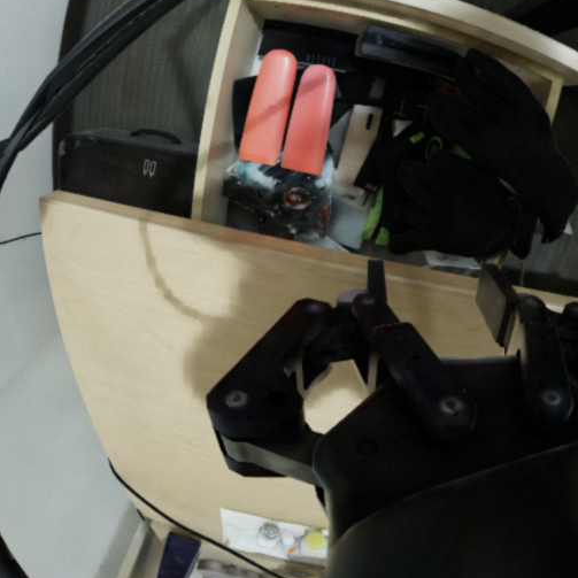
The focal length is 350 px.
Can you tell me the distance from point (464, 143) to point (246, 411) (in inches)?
11.34

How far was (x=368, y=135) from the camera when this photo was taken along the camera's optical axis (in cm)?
33.0

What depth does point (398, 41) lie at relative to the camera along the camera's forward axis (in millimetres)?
246

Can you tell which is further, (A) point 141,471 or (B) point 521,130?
(A) point 141,471

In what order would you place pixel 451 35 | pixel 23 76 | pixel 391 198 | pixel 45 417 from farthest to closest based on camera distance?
pixel 45 417 → pixel 23 76 → pixel 391 198 → pixel 451 35

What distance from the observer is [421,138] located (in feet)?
1.04

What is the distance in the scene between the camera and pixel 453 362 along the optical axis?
8.9 centimetres

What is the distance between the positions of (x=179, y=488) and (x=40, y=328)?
1.05 metres

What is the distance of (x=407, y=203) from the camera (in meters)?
0.34

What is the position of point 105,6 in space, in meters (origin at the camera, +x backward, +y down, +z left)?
(-0.782, -0.877, 0.666)

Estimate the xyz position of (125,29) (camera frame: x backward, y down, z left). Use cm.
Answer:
(-6.8, -6.5, 4.7)

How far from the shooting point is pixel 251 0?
24.7cm

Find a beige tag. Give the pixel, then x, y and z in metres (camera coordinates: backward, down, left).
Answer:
(365,136), at (-0.331, -0.158, -0.077)

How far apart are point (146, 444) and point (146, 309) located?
7.95 inches

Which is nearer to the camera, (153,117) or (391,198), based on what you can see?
(391,198)

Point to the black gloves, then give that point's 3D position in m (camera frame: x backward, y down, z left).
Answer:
(531,168), at (-0.232, -0.098, -0.203)

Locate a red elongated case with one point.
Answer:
[254,145]

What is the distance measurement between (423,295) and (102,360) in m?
0.29

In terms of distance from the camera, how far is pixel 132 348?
28.6 centimetres

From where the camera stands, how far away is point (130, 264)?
243mm
